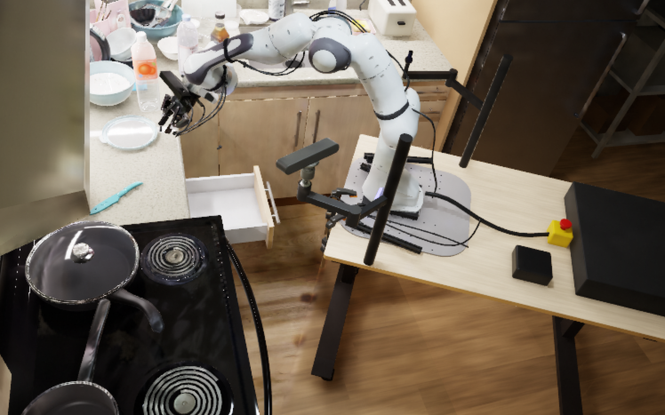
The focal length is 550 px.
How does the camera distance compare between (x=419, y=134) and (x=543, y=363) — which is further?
(x=419, y=134)

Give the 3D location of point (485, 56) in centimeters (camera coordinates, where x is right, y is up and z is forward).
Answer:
(68.4, 67.4, 247.0)

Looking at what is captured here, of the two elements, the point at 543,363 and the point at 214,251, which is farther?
the point at 543,363

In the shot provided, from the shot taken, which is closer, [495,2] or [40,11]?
[40,11]

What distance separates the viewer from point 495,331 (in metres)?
2.68

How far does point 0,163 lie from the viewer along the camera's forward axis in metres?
0.64

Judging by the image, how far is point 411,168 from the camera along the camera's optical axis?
7.041 ft

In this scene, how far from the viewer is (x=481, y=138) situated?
111.89 inches

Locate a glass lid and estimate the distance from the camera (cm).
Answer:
(96, 250), 145.1 cm

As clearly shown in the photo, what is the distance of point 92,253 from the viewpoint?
1.44 metres

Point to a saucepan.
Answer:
(71, 399)

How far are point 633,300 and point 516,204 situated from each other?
0.52 meters

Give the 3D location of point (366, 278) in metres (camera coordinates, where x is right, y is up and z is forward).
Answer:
(0.172, -0.358, 2.790)

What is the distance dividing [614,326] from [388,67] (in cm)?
107.1

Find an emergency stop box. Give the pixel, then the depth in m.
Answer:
[564,236], 1.914 m

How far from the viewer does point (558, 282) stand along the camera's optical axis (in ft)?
6.03

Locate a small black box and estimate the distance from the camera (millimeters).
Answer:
(532, 268), 1795 millimeters

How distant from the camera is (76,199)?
0.66 m

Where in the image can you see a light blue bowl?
(117,95)

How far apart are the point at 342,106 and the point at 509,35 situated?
79.6 cm

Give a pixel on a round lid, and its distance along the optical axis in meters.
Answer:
(128, 131), 2.005 meters

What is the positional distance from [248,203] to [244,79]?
616 millimetres

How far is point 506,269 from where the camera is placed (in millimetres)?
1849
